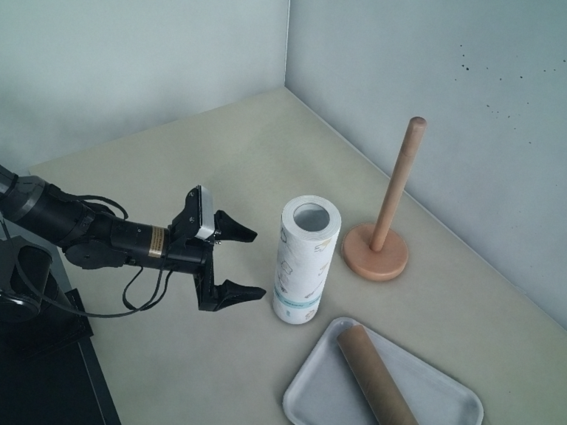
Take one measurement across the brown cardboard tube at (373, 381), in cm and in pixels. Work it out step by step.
Physical span ≈ 4.8 cm
Edge pixels: (361, 388), (389, 373)
Apparent span = sqrt((389 - 361)^2 + (388 - 373)^2) = 32 px
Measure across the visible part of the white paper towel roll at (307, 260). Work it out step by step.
Physical span ≈ 7.7 cm
Edge pixels: (277, 253), (329, 266)
Apparent span = sqrt((329 - 277)^2 + (266 - 253)^2) = 54 px
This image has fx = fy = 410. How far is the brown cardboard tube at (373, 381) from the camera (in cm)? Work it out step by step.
Distance from the camera = focal length * physical span / apparent span = 410 * 4.8 / 32 = 61.5 cm
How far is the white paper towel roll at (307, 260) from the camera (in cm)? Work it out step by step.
Distance from the camera = focal length * physical span / apparent span = 410 * 7.7 / 54 = 58.5 cm
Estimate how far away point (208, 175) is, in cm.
95.1
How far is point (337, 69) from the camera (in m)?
0.985
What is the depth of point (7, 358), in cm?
62.1
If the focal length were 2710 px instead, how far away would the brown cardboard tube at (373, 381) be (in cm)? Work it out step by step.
Distance from the camera = focal length * physical span / apparent span = 2710 * 4.8 / 32 = 406.5 cm
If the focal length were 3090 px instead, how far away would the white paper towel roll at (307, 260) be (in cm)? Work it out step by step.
Distance from the camera = focal length * physical span / apparent span = 3090 * 7.7 / 54 = 440.6 cm
